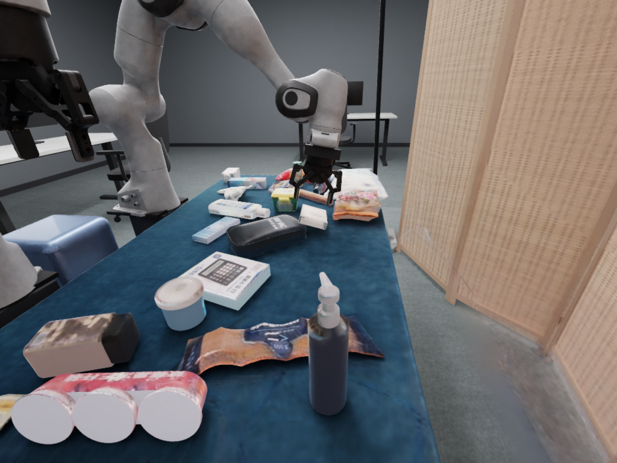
> From the spaghetti pack located at (231, 350), how far is the white box located at (313, 218), in mm? Number only.
414
> How far is the round tub located at (175, 319) from where the picture was taken, in mm? Number only.
464
> Between pixel (207, 202) and the white box located at (313, 218), what's closest to the camera?
white box located at (313, 218)
> At what distance from the camera does the spaghetti pack located at (231, 350) appear, in mm? Number only.
414
> Which is closer to the camera if you compare pixel (259, 416) and the black zip pouch located at (264, 236)?
pixel (259, 416)
